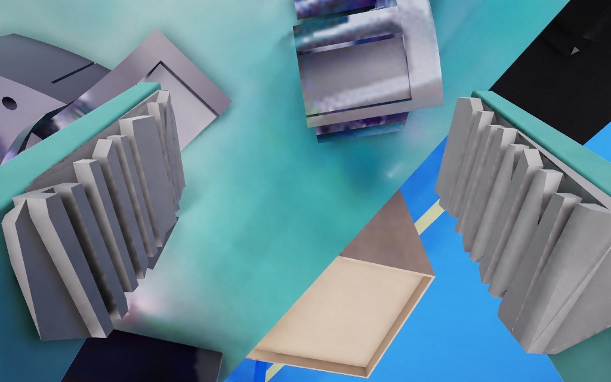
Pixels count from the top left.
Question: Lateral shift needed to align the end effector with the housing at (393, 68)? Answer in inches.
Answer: 0.9 in to the right

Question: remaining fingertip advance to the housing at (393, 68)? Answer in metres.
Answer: Approx. 0.035 m

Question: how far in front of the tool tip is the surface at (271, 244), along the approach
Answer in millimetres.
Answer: Approx. 89 mm

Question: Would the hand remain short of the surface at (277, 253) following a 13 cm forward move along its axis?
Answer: No

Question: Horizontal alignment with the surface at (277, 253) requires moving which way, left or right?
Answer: Left

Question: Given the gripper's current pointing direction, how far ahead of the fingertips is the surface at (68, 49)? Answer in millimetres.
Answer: Approx. 88 mm

